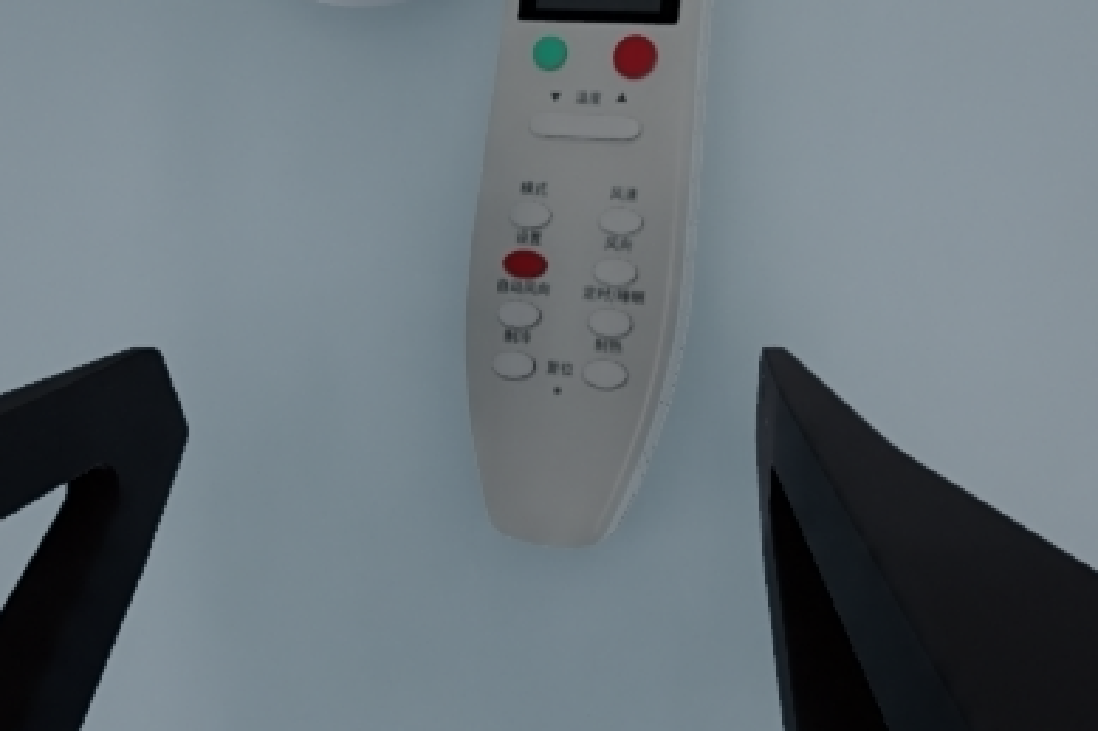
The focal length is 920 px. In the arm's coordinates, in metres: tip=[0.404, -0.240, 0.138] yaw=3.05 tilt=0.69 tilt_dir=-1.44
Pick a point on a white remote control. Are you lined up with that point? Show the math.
White remote control: at (540, 241)
Spot straight below the gripper: (583, 383)
Error right in the image ≈ -0.007 m
Error up in the image ≈ 0.026 m
Image right, in the arm's axes = (cos(yaw), sin(yaw)) = (cos(3.05), sin(3.05)) = (-0.996, 0.091)
Image up, in the arm's axes = (-sin(yaw), cos(yaw)) = (-0.091, -0.996)
Move = error right · image right + error up · image up = -0.007 · (-0.996, 0.091) + 0.026 · (-0.091, -0.996) = (0.005, -0.027) m
New position = tip + move = (0.404, -0.240) + (0.005, -0.027) = (0.409, -0.267) m
Length of the move = √(0.005² + (-0.027)²) = 0.027 m
Lined up (within 0.02 m)? 0.027 ≥ 0.02, so no
